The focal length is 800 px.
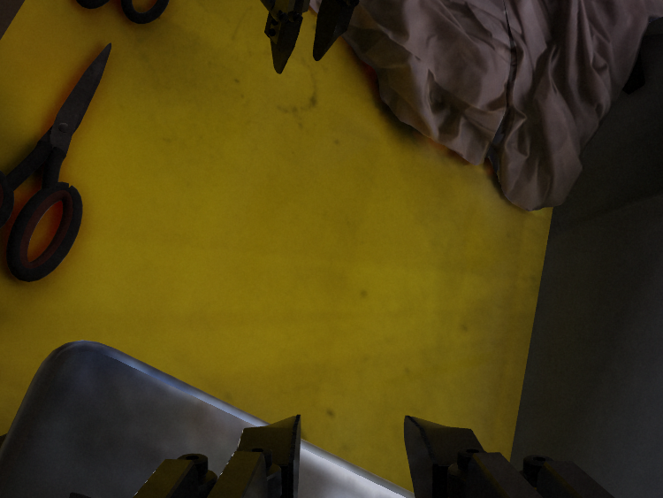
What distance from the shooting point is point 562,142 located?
76.1 cm

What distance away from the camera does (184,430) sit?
36.5 cm

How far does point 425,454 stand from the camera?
18.1cm

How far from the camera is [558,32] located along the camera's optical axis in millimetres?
750

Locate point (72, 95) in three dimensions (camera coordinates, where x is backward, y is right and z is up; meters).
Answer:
(-0.555, -0.180, 0.107)

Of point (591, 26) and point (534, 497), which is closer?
point (534, 497)

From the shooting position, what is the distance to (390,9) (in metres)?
0.688

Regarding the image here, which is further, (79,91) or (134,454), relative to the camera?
(79,91)

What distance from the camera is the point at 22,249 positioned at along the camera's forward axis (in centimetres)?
50.5

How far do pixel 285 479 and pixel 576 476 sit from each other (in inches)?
2.39

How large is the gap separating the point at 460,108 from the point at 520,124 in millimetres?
64

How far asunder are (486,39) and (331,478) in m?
0.448

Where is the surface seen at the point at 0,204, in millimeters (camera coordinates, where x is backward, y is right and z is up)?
(-505, -210, 28)

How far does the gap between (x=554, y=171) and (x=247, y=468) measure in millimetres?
677

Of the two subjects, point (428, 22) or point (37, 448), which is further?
point (428, 22)

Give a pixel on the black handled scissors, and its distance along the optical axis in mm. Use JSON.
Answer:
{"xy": [130, 12], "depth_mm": 595}

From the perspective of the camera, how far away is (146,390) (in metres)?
0.358

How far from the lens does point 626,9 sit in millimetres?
771

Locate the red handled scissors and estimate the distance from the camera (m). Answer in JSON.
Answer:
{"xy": [70, 112], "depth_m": 0.550}
